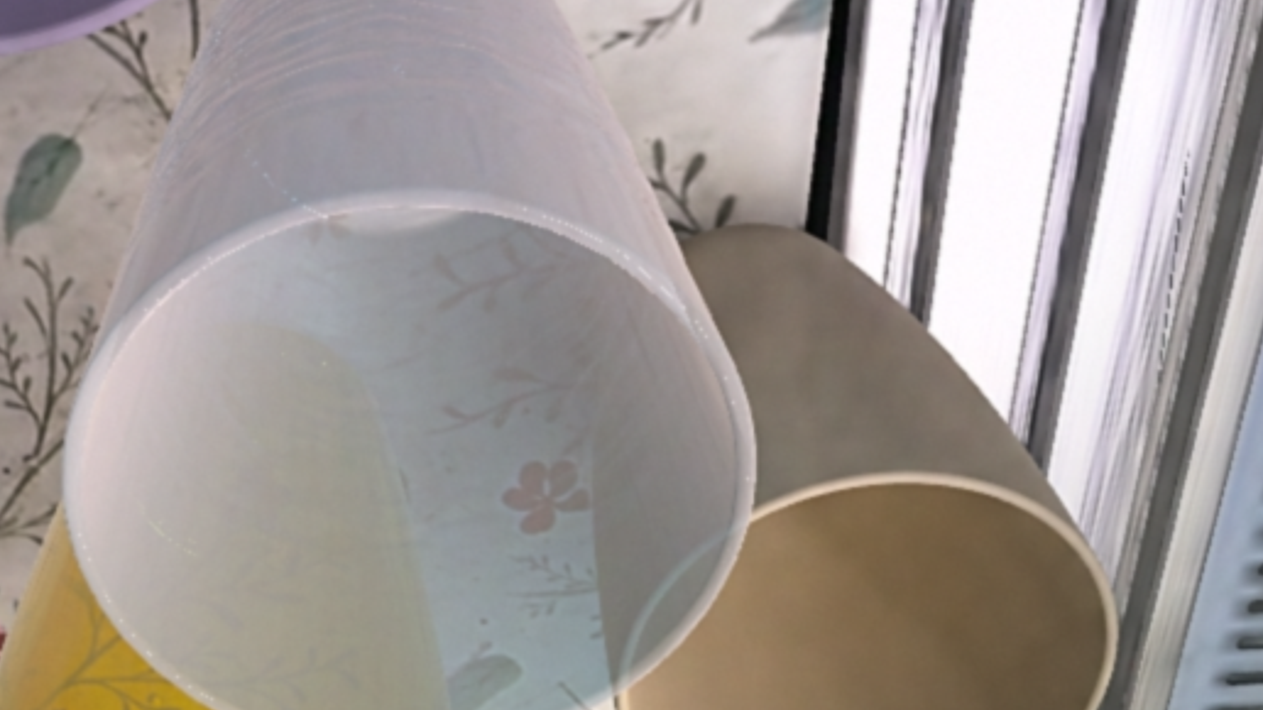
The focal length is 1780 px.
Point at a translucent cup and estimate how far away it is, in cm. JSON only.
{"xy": [405, 201], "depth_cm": 19.3}
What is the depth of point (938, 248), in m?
0.356
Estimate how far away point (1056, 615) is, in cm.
29.3
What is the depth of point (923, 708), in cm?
31.3
